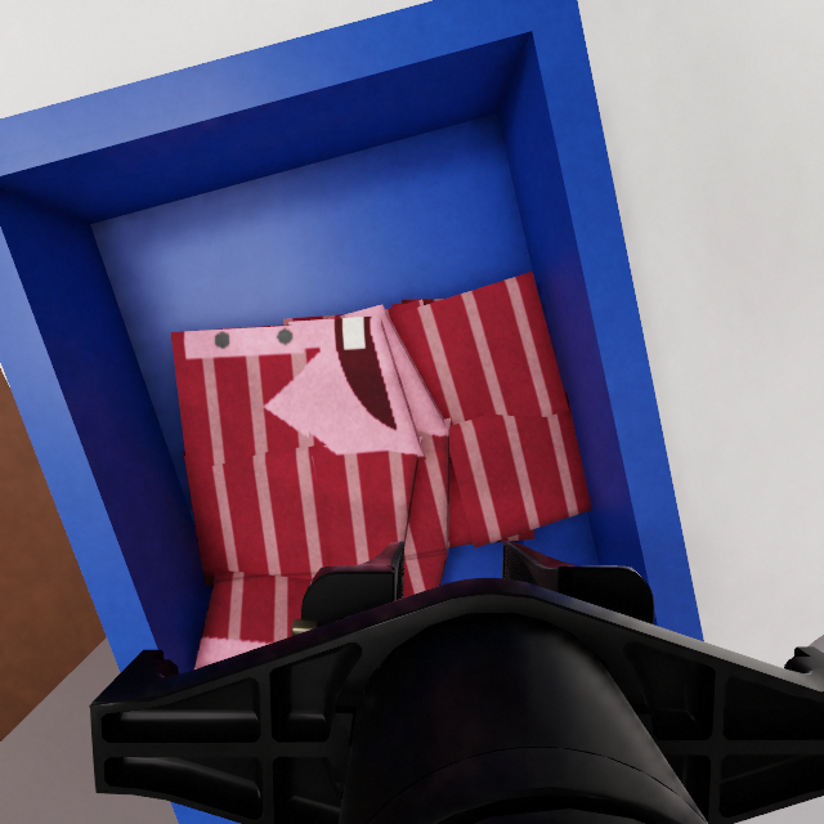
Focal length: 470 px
| horizontal and vertical gripper correction for point x=809, y=365 | right: 24.1 cm, up: 8.3 cm |
| gripper lateral delta to point x=10, y=153 | left: 18.9 cm |
| point x=771, y=162 lateral offset from the gripper axis | right: 20.3 cm |
